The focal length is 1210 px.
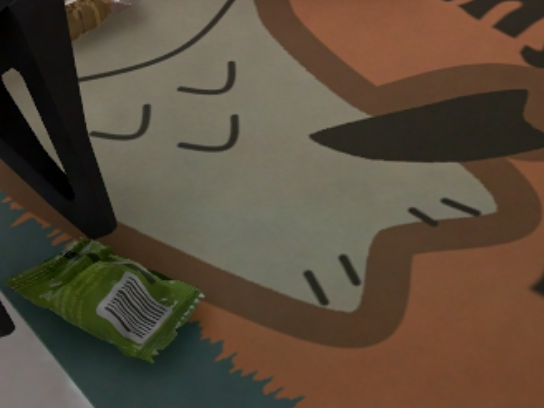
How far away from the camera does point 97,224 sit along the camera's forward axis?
14.85 inches

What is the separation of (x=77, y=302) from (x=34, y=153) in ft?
0.171

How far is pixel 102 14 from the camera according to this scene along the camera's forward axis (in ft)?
1.576

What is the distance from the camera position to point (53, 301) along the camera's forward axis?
14.49 inches

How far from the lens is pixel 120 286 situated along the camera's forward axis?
14.39 inches

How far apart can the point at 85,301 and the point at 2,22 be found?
0.283 ft

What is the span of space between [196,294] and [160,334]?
0.019 m

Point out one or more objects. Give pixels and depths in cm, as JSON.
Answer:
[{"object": "brown nut snack packet", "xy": [85, 5], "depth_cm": 47.5}, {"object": "green candy packet", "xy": [136, 307], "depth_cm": 36.5}]

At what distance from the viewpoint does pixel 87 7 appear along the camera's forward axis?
47.6cm

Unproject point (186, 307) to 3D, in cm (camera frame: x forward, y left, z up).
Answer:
(36.8, 2.6, -3.2)

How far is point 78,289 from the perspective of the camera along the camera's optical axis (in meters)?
0.365

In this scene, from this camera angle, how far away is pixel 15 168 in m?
0.385

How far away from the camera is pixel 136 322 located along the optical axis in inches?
14.33

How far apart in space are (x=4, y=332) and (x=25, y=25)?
8.8 centimetres

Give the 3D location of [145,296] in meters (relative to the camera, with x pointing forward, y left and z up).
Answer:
(0.368, 0.039, -0.028)
